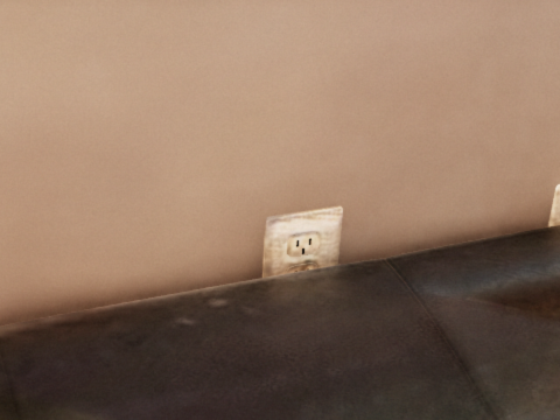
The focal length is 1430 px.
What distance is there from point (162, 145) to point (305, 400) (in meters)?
0.260

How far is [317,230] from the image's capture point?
1395 mm

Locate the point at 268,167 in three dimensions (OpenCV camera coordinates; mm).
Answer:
(-10, -40, 1335)

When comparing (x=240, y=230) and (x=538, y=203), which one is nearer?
(x=240, y=230)

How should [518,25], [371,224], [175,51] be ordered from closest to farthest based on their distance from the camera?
[175,51], [518,25], [371,224]

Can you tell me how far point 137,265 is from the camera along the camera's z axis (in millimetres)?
1358

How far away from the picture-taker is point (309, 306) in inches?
52.87

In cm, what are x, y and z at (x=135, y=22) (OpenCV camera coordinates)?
(-12.0, -15.6, 119.7)

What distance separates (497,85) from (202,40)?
0.304m

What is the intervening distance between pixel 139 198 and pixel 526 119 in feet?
1.267

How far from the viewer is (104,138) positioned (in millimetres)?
1258

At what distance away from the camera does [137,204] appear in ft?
4.311

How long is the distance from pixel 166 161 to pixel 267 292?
0.553ft

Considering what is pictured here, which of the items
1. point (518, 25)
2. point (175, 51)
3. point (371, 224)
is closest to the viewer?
point (175, 51)

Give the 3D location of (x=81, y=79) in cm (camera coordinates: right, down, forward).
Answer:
(-16.9, -11.0, 121.4)

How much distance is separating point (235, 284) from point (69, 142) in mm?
234

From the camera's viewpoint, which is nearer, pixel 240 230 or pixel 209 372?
pixel 209 372

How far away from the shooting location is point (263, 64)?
1262 millimetres

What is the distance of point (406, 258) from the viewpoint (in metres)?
1.425

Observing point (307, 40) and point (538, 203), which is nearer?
point (307, 40)

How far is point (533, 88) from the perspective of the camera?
137.6 centimetres

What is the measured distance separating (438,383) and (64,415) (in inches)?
12.78

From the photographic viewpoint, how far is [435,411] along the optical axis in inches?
48.44
